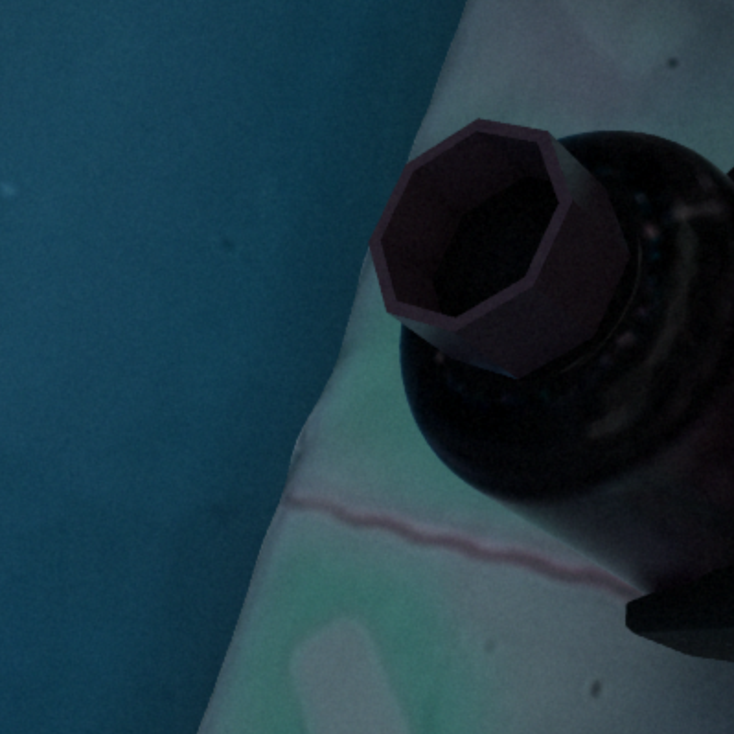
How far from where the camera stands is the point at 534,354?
6.42 inches

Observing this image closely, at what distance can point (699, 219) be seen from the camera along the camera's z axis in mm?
165

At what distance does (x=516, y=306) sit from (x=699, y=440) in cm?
2.5

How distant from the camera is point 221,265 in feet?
1.197

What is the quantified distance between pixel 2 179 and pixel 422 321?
0.578ft

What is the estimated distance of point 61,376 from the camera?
1.092ft

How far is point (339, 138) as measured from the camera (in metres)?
0.391

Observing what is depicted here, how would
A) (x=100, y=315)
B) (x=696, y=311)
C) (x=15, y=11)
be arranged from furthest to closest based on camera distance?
1. (x=100, y=315)
2. (x=15, y=11)
3. (x=696, y=311)

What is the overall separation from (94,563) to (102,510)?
11 millimetres

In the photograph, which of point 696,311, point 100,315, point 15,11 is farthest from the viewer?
point 100,315

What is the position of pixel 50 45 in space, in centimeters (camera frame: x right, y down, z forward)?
(-6.1, -6.2, 32.2)

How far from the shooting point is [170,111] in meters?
0.348

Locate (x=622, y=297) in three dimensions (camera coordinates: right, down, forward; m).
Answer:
(0.026, -0.007, 0.164)

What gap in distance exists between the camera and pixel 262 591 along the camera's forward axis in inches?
13.09

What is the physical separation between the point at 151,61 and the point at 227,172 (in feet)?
0.105

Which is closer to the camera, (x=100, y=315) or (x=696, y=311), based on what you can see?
(x=696, y=311)

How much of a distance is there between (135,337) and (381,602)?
8.0cm

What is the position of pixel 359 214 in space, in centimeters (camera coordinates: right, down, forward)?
(-0.2, -3.7, 39.9)

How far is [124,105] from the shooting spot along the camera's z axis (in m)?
0.338

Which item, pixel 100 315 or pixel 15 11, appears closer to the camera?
pixel 15 11

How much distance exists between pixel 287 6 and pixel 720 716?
19.0 centimetres

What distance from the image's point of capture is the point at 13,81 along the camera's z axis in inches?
12.44
